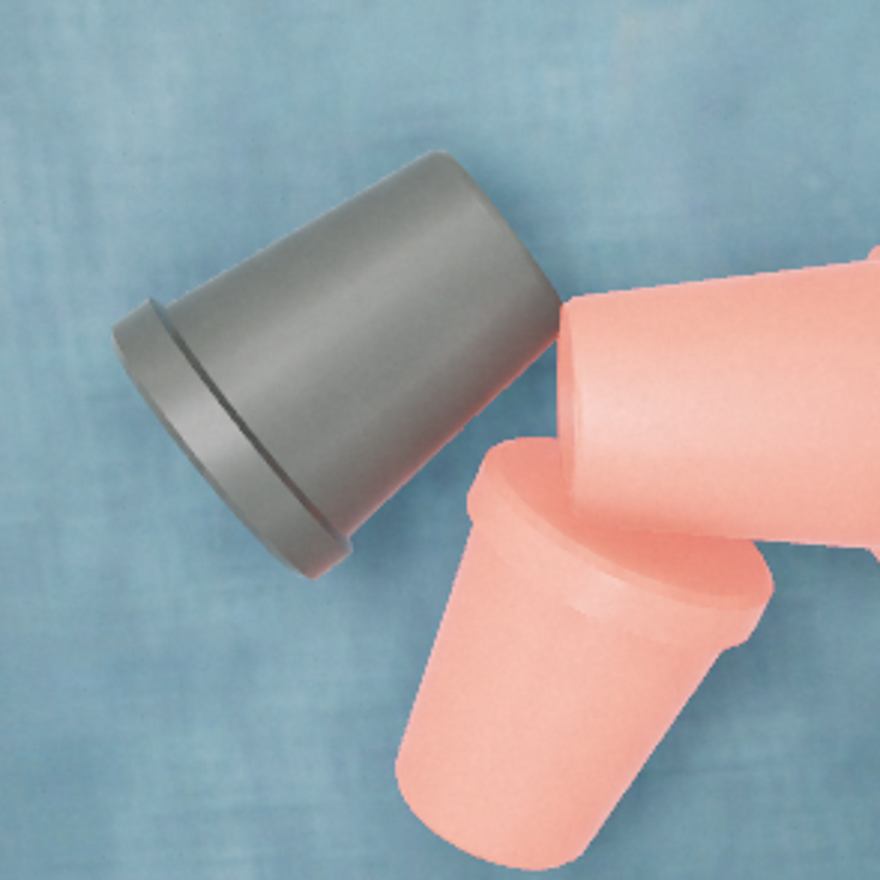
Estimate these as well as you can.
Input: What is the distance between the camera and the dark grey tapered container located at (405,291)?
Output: Maybe 175 millimeters.
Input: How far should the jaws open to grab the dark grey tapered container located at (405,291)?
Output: Approximately 23 millimeters.
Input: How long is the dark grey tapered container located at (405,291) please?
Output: That's around 34 millimeters.
